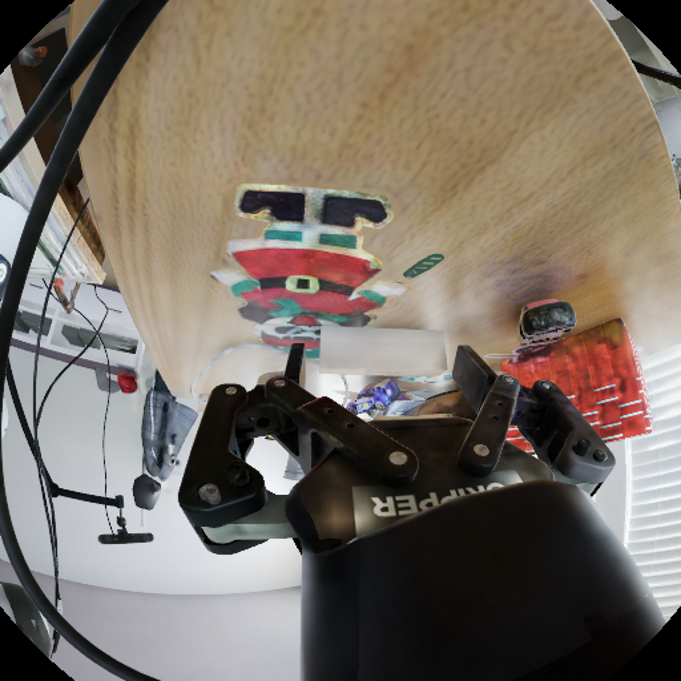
I need to move sideways to line up with the spot at (x=383, y=407), and the move is 2.1 centimeters right.
To be in line with the spot at (x=202, y=322), the fingertips should slide 10.9 centimeters left.
Relative to the end effector, the spot at (x=542, y=363) falls on the right.
Straight-line range from the fingertips to the toy car near (x=374, y=394): 11.6 centimeters.
